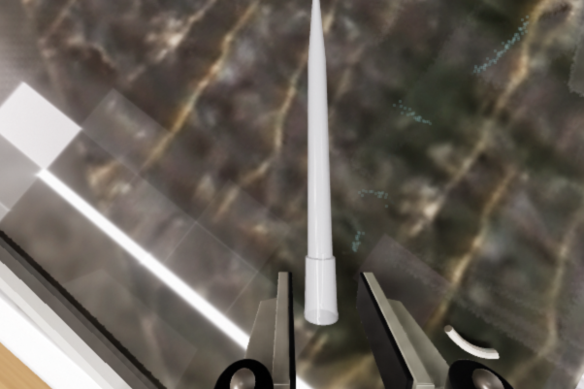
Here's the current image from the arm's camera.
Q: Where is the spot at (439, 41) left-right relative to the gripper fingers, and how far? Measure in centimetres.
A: Right: 6.1 cm.
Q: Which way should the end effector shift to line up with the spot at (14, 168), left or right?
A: Left.
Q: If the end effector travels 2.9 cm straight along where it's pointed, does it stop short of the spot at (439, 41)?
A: Yep.
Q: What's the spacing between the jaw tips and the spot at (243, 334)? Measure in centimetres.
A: 4.4 cm.
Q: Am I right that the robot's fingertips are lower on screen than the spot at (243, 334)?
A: Nope.
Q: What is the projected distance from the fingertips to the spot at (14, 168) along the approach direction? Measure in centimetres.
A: 3.2 cm.
